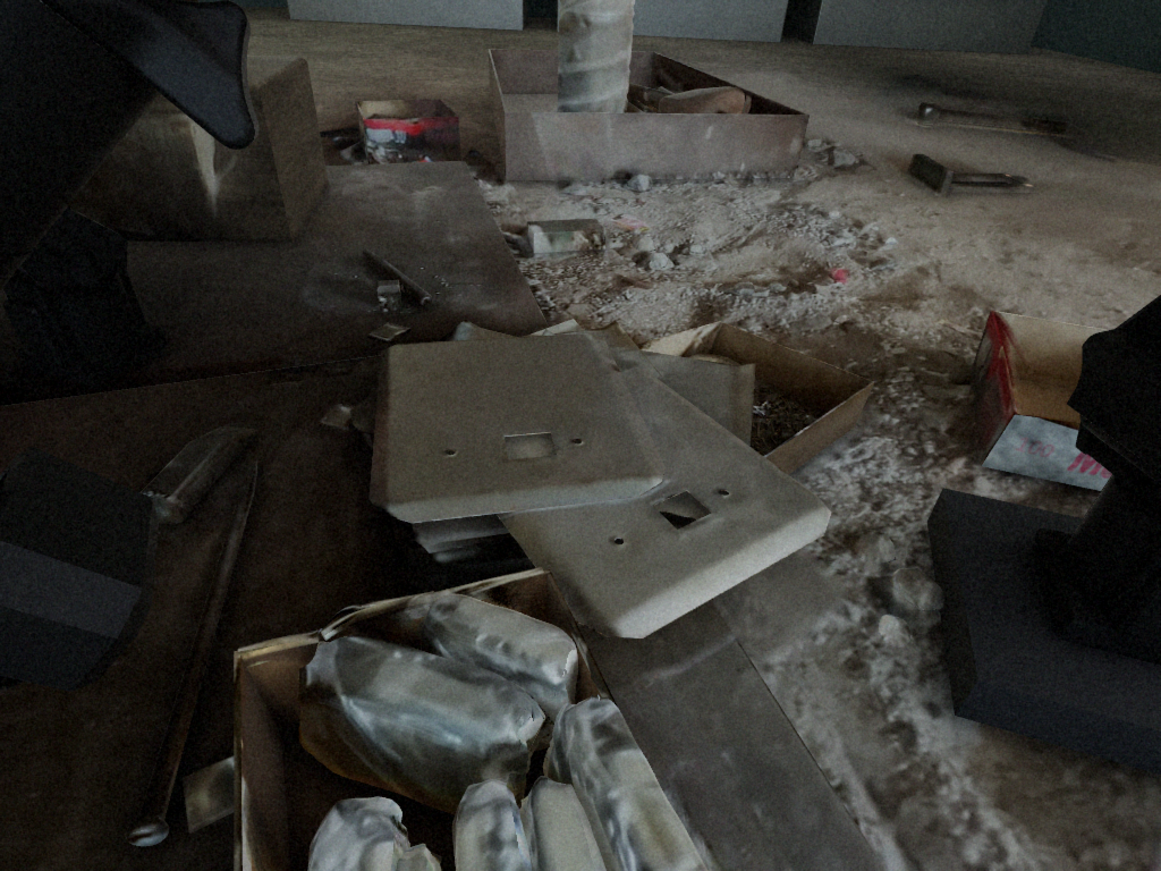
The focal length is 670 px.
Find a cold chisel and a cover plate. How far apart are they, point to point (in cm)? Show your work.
Cold chisel: at (209, 451), depth ≈ 37.5 cm
Cover plate: at (551, 388), depth ≈ 39.3 cm
Gap across the image ≈ 19.5 cm
Depth gap = 39.3 − 37.5 = 1.8 cm
Distance = √(gap across the image² + depth gap²) = √(19.5² + 1.8²) = 19.6 cm
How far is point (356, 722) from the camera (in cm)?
21.5
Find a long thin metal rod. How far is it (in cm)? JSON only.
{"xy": [154, 811], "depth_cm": 22.7}
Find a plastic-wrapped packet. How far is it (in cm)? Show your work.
Location: (474, 726)
Edges: (298, 690), (530, 760)
Span in pixels = √((530 − 298)² + (760 − 690)²) = 242 px
True span ≈ 8.0 cm
Depth = focal length × true span / span in pixels = 670 × 8.0 / 242 = 22.1 cm
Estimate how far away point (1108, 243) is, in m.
0.898
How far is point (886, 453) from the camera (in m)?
0.489
